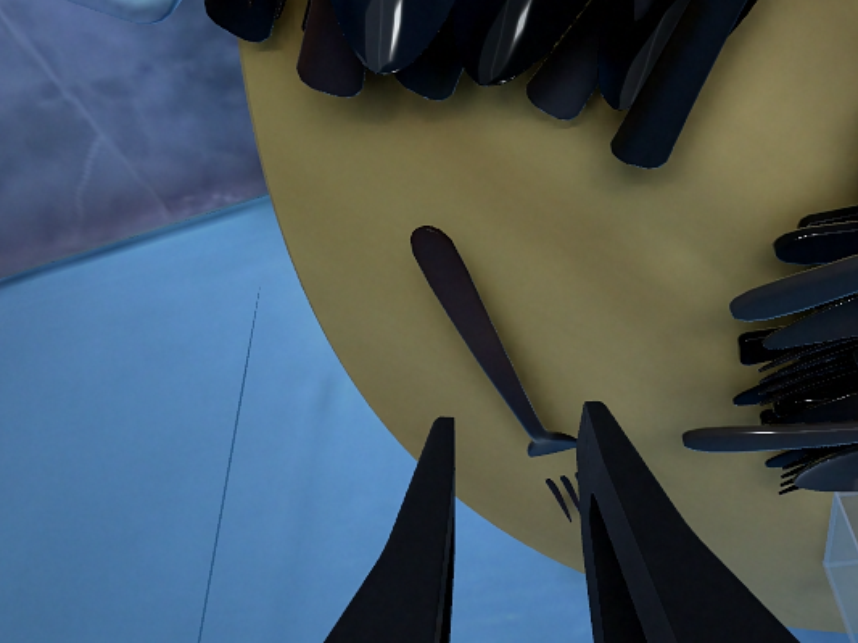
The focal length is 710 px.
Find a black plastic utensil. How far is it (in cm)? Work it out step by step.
Location: (649, 134)
Endpoints: (653, 64), (701, 88)
Apparent size = √((701 - 653)² + (88 - 64)²) = 54 px
Physical size ≈ 1.1 cm
Distance from the camera = focal length · physical size / apparent size = 710 · 1.1 / 54 = 14.5 cm
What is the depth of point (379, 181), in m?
0.175
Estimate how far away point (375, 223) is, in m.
0.184
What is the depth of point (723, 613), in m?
0.077
